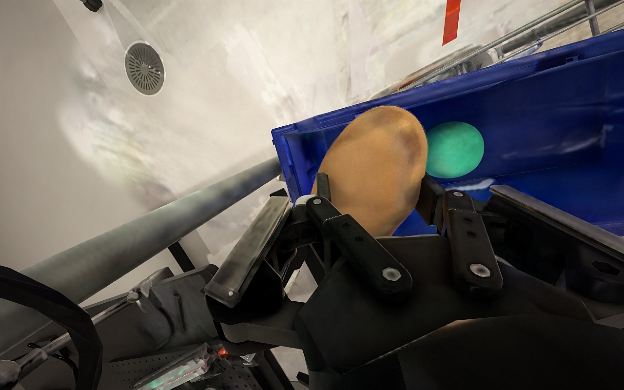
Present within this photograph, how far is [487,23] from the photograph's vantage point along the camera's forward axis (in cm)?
79.7

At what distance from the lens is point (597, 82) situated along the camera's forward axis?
9.82 inches

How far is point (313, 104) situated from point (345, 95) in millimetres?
137

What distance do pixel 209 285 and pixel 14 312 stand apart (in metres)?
0.080

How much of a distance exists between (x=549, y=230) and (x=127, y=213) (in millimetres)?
1943

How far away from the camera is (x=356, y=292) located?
7.4cm

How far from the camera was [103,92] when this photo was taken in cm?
129.8

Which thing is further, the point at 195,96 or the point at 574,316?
the point at 195,96

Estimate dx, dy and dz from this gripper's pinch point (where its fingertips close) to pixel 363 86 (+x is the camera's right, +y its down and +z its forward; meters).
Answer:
(0.164, -0.419, 0.787)

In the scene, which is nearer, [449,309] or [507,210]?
[449,309]

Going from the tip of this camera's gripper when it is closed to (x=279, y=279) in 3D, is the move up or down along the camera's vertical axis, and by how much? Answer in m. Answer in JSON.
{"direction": "down", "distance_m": 0.037}

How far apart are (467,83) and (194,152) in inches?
52.03

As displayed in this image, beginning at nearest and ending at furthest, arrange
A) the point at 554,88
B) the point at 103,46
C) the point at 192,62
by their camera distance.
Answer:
1. the point at 554,88
2. the point at 192,62
3. the point at 103,46

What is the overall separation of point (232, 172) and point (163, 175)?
45.4 cm

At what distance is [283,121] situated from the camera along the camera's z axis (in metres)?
1.087

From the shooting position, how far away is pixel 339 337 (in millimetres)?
62

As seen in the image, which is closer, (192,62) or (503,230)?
(503,230)

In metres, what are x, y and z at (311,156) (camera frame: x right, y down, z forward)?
(-0.001, -0.056, 0.352)

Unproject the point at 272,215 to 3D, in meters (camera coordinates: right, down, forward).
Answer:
(-0.017, 0.009, 0.104)

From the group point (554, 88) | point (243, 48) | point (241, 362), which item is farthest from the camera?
point (243, 48)

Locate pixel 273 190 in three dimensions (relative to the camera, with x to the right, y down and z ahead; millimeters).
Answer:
(-192, -21, 1218)

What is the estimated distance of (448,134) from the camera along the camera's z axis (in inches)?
9.94

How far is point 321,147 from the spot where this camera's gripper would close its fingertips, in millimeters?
190

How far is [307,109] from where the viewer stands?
1.042m

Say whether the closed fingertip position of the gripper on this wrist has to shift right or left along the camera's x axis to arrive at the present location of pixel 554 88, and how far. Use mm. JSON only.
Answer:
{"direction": "right", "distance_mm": 222}

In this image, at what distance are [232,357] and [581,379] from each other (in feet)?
1.768

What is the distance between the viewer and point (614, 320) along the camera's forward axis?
71mm
